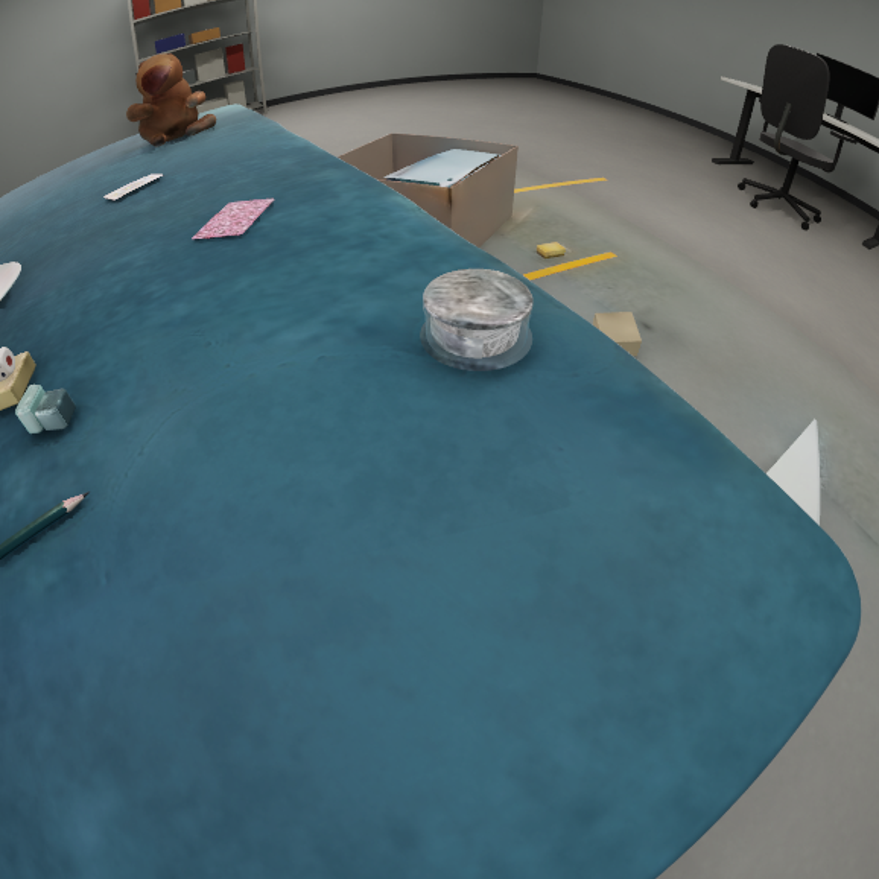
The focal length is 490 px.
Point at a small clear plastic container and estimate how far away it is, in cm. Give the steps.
Location: (485, 358)
Edge pixels: (421, 343), (530, 348)
Size in the image = sqrt((530 - 421)**2 + (348 - 343)**2) = 109 px
Real size ~ 6.3 cm
Depth = focal length * real size / size in the image = 490 * 6.3 / 109 = 28.3 cm
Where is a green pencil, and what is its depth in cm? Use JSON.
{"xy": [43, 522], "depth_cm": 17.3}
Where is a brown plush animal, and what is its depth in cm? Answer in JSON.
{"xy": [168, 101], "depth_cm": 61.8}
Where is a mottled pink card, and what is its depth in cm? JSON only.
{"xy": [239, 224], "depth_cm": 38.6}
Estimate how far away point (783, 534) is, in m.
0.203
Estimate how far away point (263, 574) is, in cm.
17.9
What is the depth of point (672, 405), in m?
0.256
